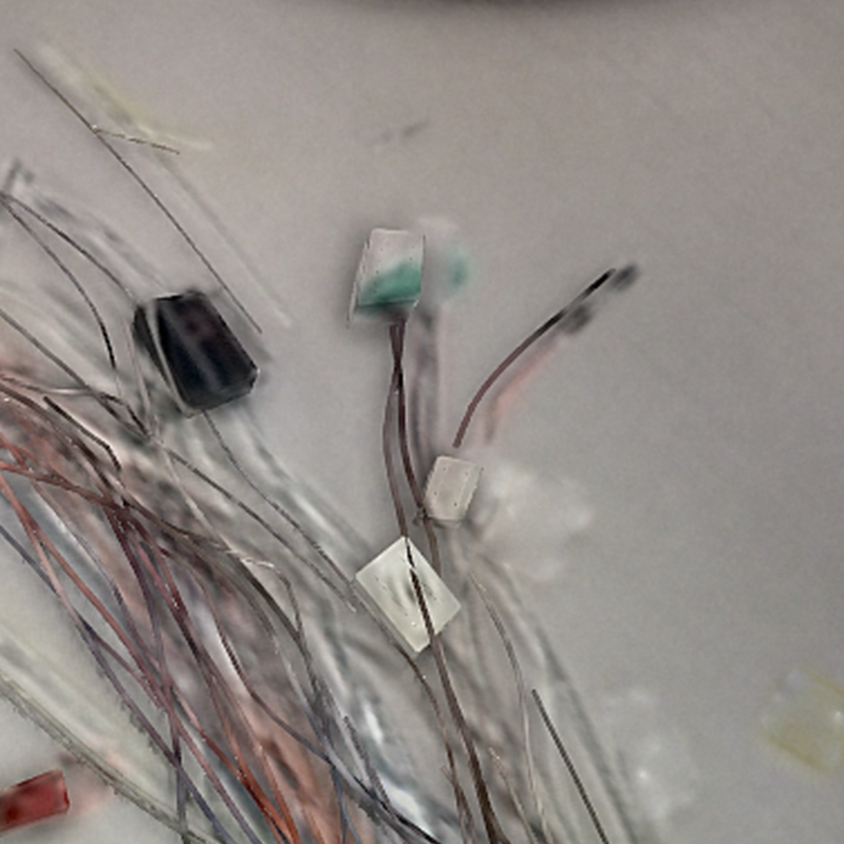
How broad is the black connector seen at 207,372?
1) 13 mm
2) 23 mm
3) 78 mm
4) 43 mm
2)
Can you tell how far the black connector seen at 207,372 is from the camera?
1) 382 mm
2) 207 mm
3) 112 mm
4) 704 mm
1)
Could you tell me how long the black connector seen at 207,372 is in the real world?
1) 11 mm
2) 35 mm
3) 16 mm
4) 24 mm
2)
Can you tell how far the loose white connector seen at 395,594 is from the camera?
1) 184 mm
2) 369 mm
2)
